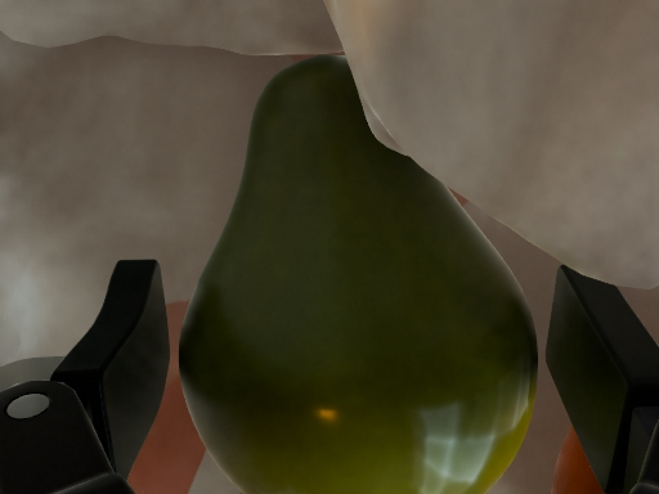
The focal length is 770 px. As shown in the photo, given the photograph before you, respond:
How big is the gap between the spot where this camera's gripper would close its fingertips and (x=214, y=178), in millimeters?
41

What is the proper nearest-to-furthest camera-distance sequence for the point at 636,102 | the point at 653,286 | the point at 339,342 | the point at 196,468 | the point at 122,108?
the point at 636,102 < the point at 653,286 < the point at 339,342 < the point at 122,108 < the point at 196,468

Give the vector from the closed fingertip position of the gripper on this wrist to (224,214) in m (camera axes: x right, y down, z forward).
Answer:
(-0.028, -0.016, 0.020)

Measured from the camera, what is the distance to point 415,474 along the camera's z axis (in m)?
0.117

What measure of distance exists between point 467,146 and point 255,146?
5.4cm

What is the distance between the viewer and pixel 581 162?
0.069 m

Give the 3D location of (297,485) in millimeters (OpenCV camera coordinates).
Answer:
(-5, 37, 120)

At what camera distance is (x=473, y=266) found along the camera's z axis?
0.405 feet

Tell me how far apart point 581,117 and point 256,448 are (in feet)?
0.249

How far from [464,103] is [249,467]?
71 millimetres

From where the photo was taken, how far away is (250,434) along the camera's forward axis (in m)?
0.119

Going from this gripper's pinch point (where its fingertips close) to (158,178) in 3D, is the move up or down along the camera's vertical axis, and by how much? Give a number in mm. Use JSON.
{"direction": "up", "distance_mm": 23}

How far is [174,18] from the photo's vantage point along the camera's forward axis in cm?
13.5

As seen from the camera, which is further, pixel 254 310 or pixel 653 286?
pixel 254 310

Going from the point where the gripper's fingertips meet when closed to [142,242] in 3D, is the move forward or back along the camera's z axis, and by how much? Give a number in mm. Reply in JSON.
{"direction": "forward", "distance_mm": 21}

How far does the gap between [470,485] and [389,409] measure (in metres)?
0.023

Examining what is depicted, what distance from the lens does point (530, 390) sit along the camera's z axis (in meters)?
0.129

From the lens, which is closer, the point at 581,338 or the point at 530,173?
the point at 530,173

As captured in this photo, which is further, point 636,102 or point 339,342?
point 339,342

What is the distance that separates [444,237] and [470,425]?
30 mm

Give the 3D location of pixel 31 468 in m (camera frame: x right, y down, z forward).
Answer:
(-0.032, 0.024, 0.083)

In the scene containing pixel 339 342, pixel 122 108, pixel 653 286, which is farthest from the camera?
pixel 122 108

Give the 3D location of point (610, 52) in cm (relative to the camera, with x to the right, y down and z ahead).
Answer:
(2.2, -1.5, 6.1)

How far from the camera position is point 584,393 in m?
0.120

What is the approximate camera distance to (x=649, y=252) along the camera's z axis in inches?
2.95

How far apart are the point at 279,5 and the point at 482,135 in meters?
0.059

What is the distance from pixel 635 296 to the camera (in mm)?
164
